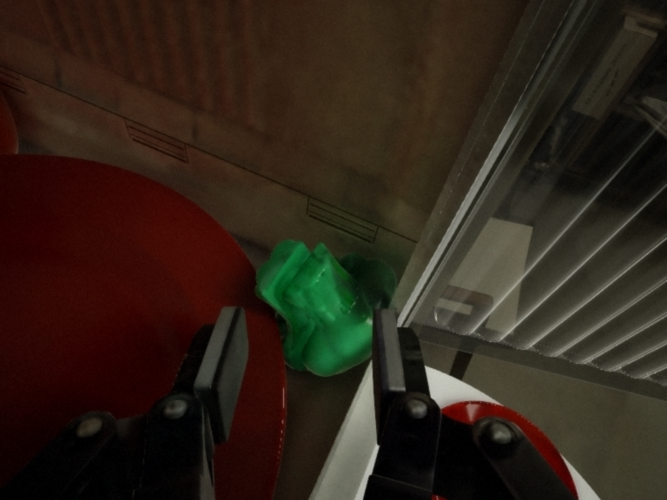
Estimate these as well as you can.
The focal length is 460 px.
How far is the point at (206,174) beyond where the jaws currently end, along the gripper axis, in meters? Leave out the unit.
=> 0.095
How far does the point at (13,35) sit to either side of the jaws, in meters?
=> 0.145 to the left
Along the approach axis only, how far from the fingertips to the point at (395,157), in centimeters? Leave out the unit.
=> 5.0
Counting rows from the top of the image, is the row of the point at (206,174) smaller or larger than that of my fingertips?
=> smaller
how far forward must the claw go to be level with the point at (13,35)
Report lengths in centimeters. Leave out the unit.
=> 12.2
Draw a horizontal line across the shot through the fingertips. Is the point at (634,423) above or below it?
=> below
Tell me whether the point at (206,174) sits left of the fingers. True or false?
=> true
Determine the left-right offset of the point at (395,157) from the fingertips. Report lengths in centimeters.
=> 3.3 to the right
